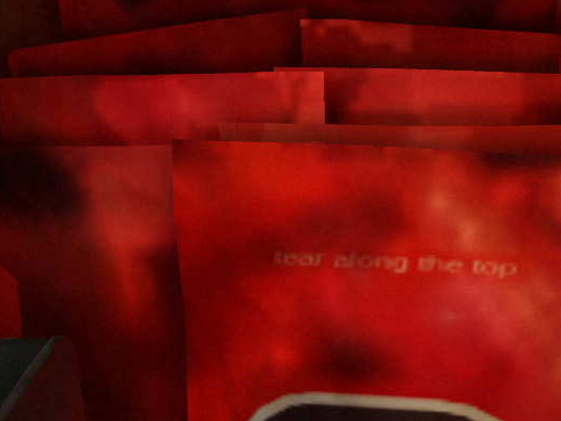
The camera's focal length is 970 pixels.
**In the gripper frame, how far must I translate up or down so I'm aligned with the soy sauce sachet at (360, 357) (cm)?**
0.2 centimeters up

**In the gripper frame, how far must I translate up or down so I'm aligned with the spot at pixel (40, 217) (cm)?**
0.7 centimeters up

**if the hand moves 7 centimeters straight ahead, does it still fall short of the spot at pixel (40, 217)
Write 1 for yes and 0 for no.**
0

